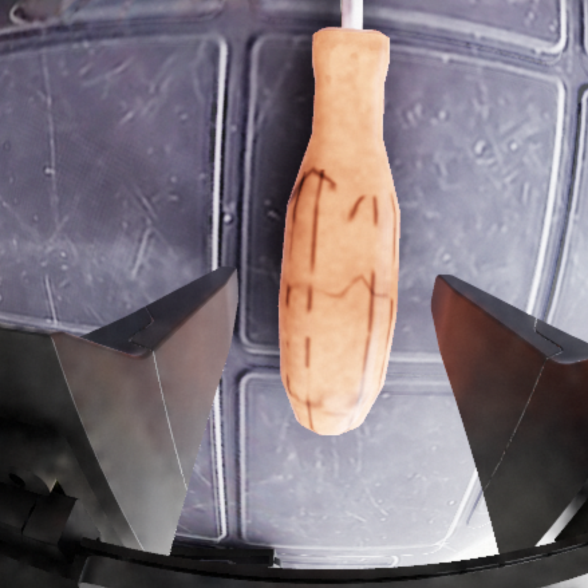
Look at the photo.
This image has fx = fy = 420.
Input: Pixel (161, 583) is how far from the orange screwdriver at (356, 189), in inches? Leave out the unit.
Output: 3.3
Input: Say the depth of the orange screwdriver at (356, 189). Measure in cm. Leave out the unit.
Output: 9.3
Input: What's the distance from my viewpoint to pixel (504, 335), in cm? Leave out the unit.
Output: 7.3
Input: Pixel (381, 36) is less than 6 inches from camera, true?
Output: yes
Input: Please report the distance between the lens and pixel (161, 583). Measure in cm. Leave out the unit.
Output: 2.9
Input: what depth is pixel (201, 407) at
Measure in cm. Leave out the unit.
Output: 8.7
